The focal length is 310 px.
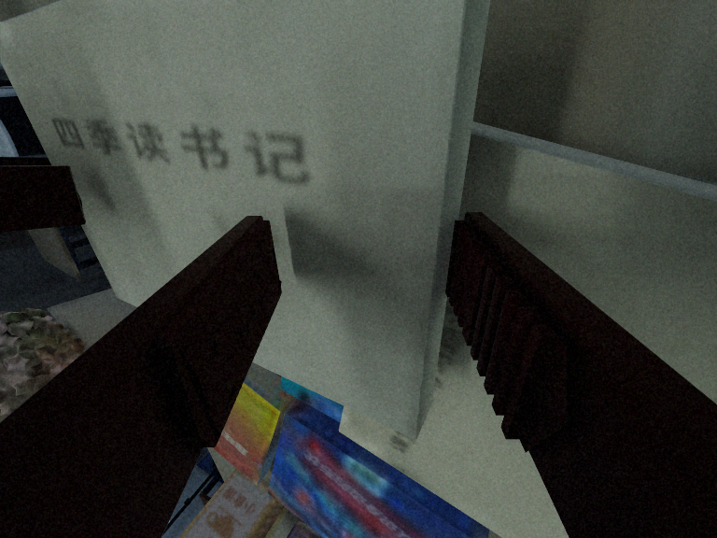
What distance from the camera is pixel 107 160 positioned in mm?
117

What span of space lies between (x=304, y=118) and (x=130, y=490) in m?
0.067

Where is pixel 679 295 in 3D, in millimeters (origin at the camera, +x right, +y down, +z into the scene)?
(84, 7, 81)

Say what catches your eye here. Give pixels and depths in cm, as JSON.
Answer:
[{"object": "stool", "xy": [44, 240], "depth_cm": 129.9}]

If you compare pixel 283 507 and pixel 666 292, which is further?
pixel 283 507

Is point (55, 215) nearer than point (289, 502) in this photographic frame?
Yes

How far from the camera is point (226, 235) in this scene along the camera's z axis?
64 mm

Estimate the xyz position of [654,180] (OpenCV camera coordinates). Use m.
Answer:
(0.071, -0.021, 0.074)

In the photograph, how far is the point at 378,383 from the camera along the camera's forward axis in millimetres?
96

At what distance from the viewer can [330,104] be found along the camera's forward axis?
0.063 m

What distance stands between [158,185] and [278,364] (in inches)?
3.08

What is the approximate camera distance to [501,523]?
0.161m

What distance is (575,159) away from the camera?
0.261ft

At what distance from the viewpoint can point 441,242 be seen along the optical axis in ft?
0.216

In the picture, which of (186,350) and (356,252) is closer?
(186,350)

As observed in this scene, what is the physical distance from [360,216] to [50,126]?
0.147 metres

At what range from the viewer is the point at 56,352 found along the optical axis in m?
0.251
